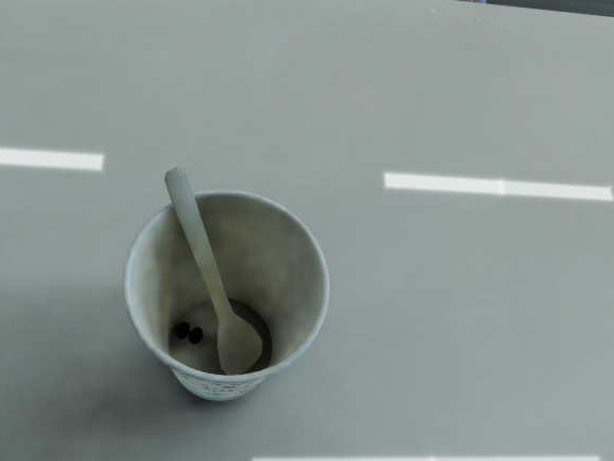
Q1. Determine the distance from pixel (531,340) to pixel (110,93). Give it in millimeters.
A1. 346 mm.

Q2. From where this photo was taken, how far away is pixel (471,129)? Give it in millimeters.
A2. 447 mm.

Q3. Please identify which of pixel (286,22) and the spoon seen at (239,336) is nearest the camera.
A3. The spoon seen at (239,336).

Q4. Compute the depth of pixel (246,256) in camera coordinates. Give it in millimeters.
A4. 296 mm.

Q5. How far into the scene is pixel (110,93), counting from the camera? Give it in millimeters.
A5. 405 mm.

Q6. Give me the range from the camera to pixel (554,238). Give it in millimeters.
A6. 412 mm.

